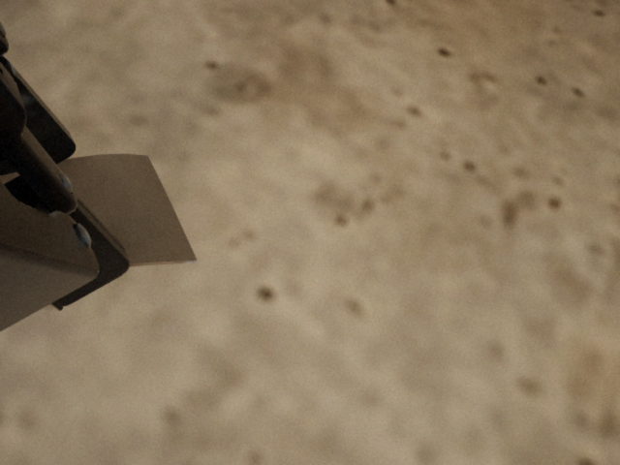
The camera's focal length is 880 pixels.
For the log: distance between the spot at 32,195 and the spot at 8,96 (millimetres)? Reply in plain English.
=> As the crow flies, the spot at 32,195 to the spot at 8,96 is 23 mm.
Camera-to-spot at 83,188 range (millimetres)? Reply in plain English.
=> The spot at 83,188 lies at roughly 239 mm from the camera.
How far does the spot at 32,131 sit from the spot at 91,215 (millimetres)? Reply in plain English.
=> A string stretched from the spot at 91,215 to the spot at 32,131 would measure 39 mm.
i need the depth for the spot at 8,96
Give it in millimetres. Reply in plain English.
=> As far as I can tell, the spot at 8,96 is 157 mm from the camera.
